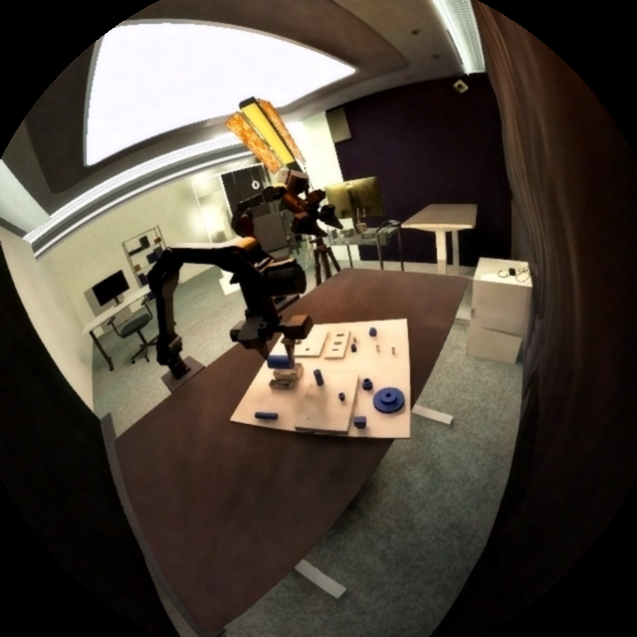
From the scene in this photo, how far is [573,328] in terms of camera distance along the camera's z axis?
1.480 ft

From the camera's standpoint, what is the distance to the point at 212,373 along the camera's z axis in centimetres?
68.2

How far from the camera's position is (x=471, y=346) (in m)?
1.52

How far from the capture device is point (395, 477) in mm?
1010

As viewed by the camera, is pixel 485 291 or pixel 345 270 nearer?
pixel 345 270

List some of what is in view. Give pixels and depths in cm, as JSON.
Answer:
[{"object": "studio light", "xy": [276, 133], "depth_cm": 60.4}, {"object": "table", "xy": [436, 222], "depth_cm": 157.5}, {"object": "white cabinet", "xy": [501, 330], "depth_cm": 131.2}]

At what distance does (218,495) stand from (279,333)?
1.737 feet

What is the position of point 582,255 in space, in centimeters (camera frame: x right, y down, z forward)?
(59.1, -14.1, 30.4)

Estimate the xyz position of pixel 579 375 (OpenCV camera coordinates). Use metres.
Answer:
(0.678, 0.149, 0.362)

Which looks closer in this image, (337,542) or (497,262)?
(337,542)

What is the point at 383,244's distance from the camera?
5.306 feet

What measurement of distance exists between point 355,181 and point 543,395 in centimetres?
184.4

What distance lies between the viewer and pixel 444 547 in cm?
61.7

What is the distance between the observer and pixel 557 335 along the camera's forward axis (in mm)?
638

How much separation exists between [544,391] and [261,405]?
3.638 ft

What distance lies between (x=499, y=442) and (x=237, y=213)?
1677 millimetres

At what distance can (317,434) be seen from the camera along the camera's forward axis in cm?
42.9

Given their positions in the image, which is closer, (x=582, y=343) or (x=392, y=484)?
(x=582, y=343)
